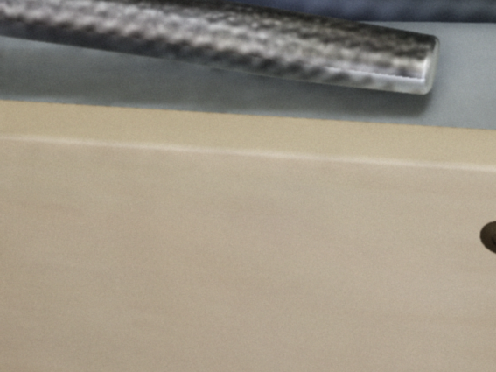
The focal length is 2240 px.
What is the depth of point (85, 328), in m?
0.51
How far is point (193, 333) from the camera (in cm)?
49.8
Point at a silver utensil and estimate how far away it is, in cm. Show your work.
Pixel: (219, 36)
Edge pixels: (211, 67), (221, 0)
Apparent size = sqrt((221 - 211)^2 + (67 - 0)^2) = 68 px
Physical size: about 1.8 cm
Distance = focal length * physical size / apparent size = 2240 * 1.8 / 68 = 59.3 cm
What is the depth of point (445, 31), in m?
0.60
